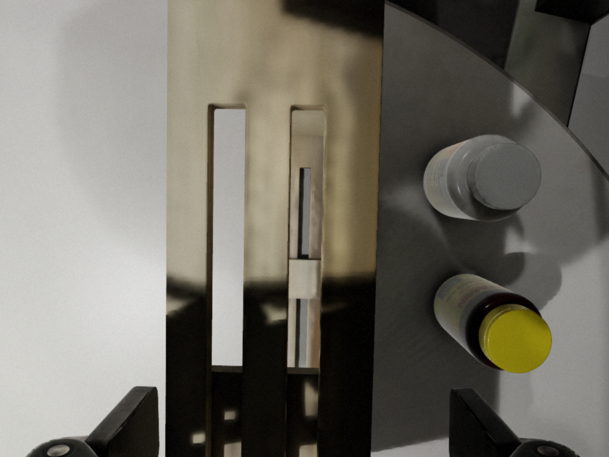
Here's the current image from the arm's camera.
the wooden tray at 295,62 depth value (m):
0.130
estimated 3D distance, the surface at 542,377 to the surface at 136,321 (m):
0.334
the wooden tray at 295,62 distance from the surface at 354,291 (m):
0.060
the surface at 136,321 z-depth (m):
0.423
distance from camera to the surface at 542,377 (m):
0.424
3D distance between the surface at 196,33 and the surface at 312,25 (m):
0.029
